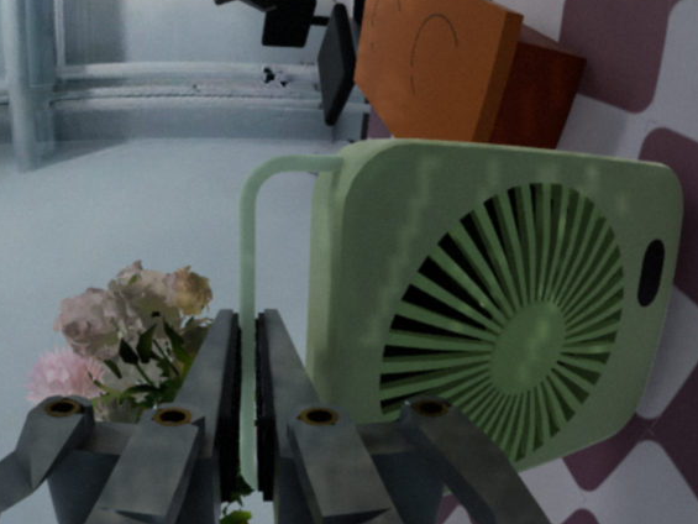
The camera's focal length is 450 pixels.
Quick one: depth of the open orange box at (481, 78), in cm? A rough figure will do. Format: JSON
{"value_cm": 24}
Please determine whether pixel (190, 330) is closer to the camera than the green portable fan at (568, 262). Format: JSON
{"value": false}
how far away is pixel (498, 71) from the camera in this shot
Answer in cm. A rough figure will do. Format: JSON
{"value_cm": 23}
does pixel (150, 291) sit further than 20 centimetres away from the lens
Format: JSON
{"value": true}
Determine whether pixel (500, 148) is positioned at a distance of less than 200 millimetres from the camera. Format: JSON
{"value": true}
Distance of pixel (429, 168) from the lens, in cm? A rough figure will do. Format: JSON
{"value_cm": 13}
